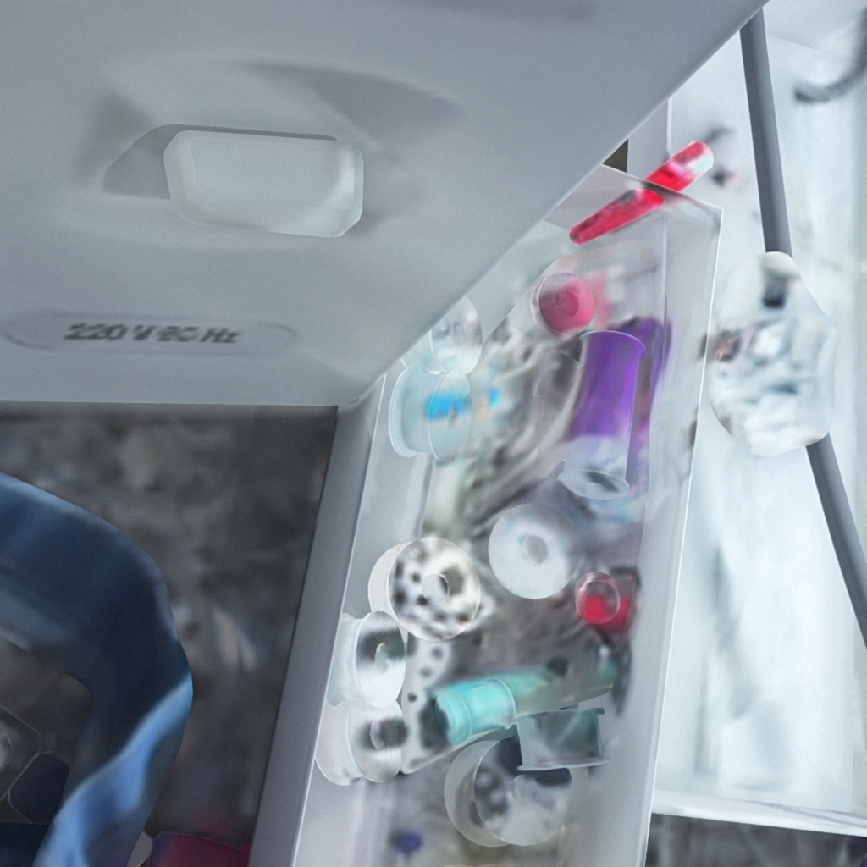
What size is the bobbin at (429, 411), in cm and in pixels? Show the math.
True span ≈ 1.6 cm
Edges: (425, 452), (434, 374)
Apparent span = √((434 − 425)² + (452 − 374)²) = 79 px
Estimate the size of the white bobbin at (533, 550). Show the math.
True span ≈ 2.0 cm
Edges: (533, 502), (533, 598)
Apparent span = 598 − 502 = 96 px
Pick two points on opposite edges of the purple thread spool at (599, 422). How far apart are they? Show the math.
True span ≈ 3.7 cm
Edges: (591, 498), (611, 331)
Apparent span = √((611 − 591)² + (498 − 331)²) = 168 px
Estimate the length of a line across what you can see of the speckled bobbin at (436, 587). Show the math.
True span ≈ 2.4 cm
Edges: (370, 605), (478, 577)
Apparent span = √((478 − 370)² + (605 − 577)²) = 112 px
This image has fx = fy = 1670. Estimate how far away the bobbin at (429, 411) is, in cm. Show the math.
Distance from the camera = focal length × true span / apparent span = 1670 × 1.6 / 79 = 33.8 cm
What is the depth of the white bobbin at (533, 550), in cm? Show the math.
Distance from the camera = focal length × true span / apparent span = 1670 × 2.0 / 96 = 34.8 cm
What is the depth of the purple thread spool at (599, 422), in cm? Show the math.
Distance from the camera = focal length × true span / apparent span = 1670 × 3.7 / 168 = 36.8 cm
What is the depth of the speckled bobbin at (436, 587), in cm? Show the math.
Distance from the camera = focal length × true span / apparent span = 1670 × 2.4 / 112 = 35.8 cm
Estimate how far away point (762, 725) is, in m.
0.401
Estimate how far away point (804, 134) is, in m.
0.442
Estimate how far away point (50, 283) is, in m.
0.265
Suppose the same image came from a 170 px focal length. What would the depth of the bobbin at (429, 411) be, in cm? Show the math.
Distance from the camera = focal length × true span / apparent span = 170 × 1.6 / 79 = 3.4 cm
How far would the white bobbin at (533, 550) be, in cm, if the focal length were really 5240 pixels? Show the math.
Distance from the camera = focal length × true span / apparent span = 5240 × 2.0 / 96 = 109.2 cm
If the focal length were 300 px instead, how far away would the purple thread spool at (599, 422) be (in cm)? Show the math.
Distance from the camera = focal length × true span / apparent span = 300 × 3.7 / 168 = 6.6 cm
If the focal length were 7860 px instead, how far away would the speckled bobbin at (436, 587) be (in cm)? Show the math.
Distance from the camera = focal length × true span / apparent span = 7860 × 2.4 / 112 = 168.4 cm
